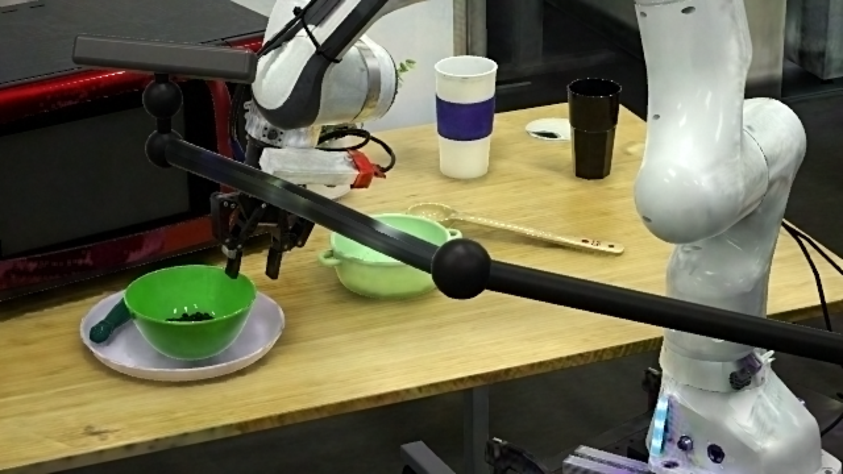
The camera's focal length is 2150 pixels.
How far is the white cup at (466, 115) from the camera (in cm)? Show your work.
True size ≈ 17.7 cm
Edges: (466, 55), (466, 178)
Size in pixels = 178 - 55 = 123 px
Distance = focal length · true size / size in pixels = 2150 · 17.7 / 123 = 309.4 cm
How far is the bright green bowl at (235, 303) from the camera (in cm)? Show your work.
True size ≈ 14.1 cm
Edges: (129, 312), (249, 312)
Size in pixels = 249 - 129 = 120 px
Distance = focal length · true size / size in pixels = 2150 · 14.1 / 120 = 252.6 cm
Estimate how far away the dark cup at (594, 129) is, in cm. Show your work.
True size ≈ 14.4 cm
Edges: (594, 78), (594, 178)
Size in pixels = 178 - 78 = 100 px
Distance = focal length · true size / size in pixels = 2150 · 14.4 / 100 = 309.6 cm
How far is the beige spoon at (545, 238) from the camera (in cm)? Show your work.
True size ≈ 30.0 cm
Edges: (408, 208), (620, 255)
Size in pixels = √((620 - 408)² + (255 - 208)²) = 217 px
Distance = focal length · true size / size in pixels = 2150 · 30.0 / 217 = 297.2 cm
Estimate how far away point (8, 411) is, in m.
2.459
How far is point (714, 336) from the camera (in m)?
1.806
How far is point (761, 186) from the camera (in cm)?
223.4
